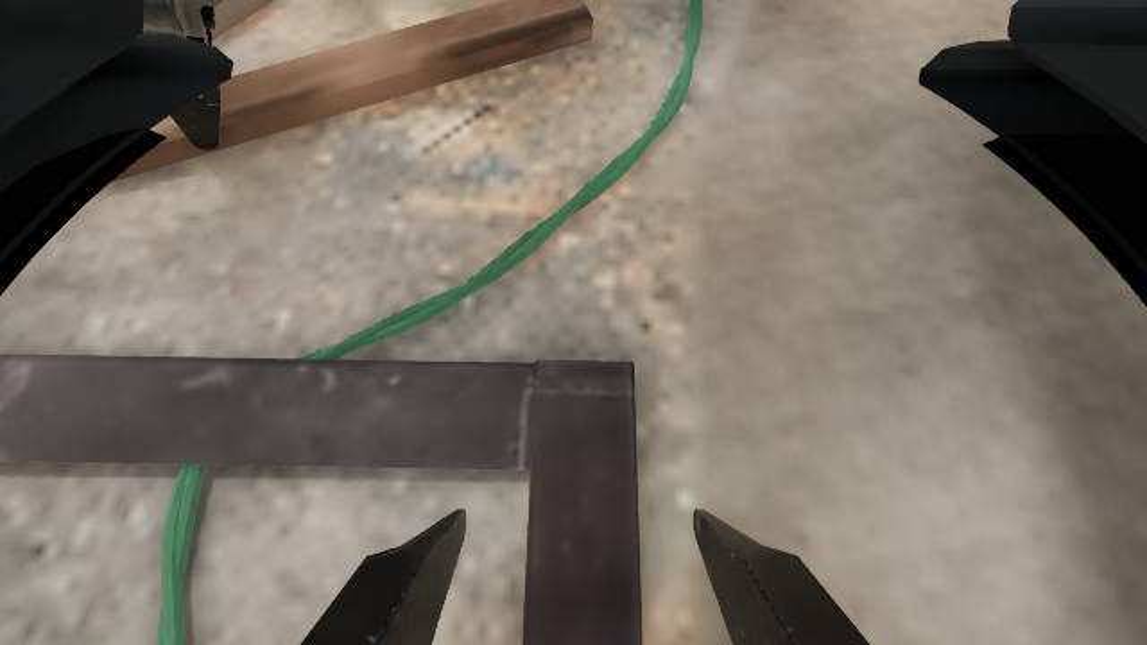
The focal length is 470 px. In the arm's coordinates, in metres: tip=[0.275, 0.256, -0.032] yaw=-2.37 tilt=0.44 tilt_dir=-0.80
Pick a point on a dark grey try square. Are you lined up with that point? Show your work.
Dark grey try square: pixel (590, 472)
Going straight down, the gripper lands at: (579, 513)
Offset right in the picture ≈ 0.003 m
Offset up in the picture ≈ 0.012 m
Picture right, in the arm's axes = (cos(yaw), sin(yaw)) = (cos(-2.37), sin(-2.37)) = (-0.717, -0.697)
Picture up, in the arm's axes = (-sin(yaw), cos(yaw)) = (0.697, -0.717)
Move = offset right · picture right + offset up · picture up = 0.003 · (-0.717, -0.697) + 0.012 · (0.697, -0.717) = (0.006, -0.011) m
Target = tip + move = (0.275, 0.256) + (0.006, -0.011) = (0.281, 0.245) m
Length of the move = √(0.006² + (-0.011)²) = 0.013 m
Lined up (within 0.02 m)? 0.013 < 0.02, so yes
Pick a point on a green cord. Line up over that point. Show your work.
Green cord: pixel (416, 314)
Going straight down, the gripper lands at: (579, 513)
Offset right in the picture ≈ -0.060 m
Offset up in the picture ≈ 0.068 m
Picture right, in the arm's axes = (cos(yaw), sin(yaw)) = (cos(-2.37), sin(-2.37)) = (-0.717, -0.697)
Picture up, in the arm's axes = (-sin(yaw), cos(yaw)) = (0.697, -0.717)
Move = offset right · picture right + offset up · picture up = -0.060 · (-0.717, -0.697) + 0.068 · (0.697, -0.717) = (0.090, -0.007) m
Target = tip + move = (0.275, 0.256) + (0.090, -0.007) = (0.365, 0.249) m
Length of the move = √(0.090² + (-0.007)²) = 0.090 m
Already lined up (within 0.02 m)? 0.090 ≥ 0.02, so no
